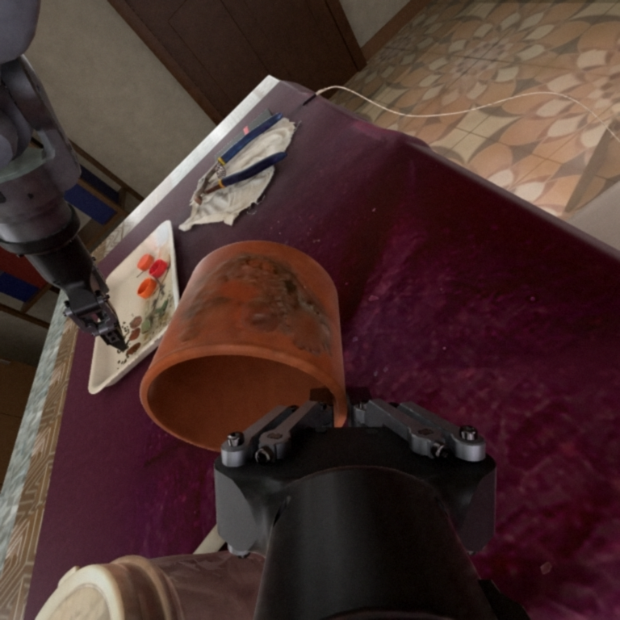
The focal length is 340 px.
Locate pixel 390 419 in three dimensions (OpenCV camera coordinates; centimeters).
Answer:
(3.1, 4.3, 13.2)

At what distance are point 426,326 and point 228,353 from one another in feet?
0.525

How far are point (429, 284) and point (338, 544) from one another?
0.237m

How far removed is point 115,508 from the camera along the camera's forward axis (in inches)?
13.97

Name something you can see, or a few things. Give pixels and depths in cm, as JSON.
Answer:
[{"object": "blue handled nippers", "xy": [257, 131], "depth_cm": 58.1}, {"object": "white crumpled rag", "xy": [228, 203], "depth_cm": 55.0}]

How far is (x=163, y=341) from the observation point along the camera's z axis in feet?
0.601

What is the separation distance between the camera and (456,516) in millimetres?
94

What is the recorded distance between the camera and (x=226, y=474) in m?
0.106

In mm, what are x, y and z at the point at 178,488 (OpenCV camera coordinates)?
(-123, 168, 318)

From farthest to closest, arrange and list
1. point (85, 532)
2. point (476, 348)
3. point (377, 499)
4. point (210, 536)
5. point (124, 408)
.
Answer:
point (124, 408) → point (85, 532) → point (210, 536) → point (476, 348) → point (377, 499)

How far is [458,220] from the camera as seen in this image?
28.6 cm

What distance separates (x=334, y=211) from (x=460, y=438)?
320 mm

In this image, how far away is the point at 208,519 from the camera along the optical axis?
0.282 m

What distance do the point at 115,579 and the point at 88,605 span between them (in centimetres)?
2.1

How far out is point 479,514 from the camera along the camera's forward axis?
10.1cm

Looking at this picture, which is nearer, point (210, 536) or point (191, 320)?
point (191, 320)

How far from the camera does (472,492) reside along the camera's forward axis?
0.322 feet

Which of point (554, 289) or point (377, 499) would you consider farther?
point (554, 289)
